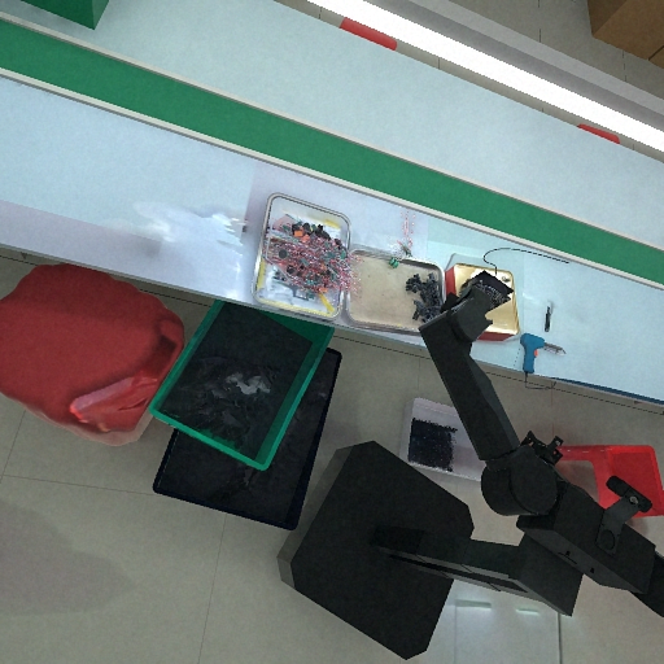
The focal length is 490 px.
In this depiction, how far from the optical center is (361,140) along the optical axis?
173.2 cm

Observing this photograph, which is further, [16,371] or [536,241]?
[536,241]

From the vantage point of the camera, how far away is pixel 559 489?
106.5cm

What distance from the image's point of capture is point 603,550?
3.390 feet

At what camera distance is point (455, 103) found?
6.472ft

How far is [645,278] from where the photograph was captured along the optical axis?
2033 millimetres

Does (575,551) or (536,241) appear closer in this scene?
(575,551)

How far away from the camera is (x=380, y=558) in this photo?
6.029 feet

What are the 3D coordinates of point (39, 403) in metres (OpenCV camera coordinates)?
(-0.837, 0.206, 1.413)

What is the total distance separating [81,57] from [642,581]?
2.002m

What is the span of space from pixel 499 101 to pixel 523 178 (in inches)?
14.39

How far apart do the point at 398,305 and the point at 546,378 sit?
60.3cm

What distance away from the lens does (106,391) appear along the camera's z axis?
4.763 ft

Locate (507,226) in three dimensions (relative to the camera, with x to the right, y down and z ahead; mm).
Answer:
(662, -398, 1861)

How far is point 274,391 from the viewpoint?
71.79 inches

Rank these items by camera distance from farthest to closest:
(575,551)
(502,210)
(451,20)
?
(502,210)
(575,551)
(451,20)

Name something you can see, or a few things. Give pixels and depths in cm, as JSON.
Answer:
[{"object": "metal tray", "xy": [340, 230], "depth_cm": 159.9}, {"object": "green plastic crate", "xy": [269, 357], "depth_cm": 185.7}]

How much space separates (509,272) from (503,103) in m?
0.843
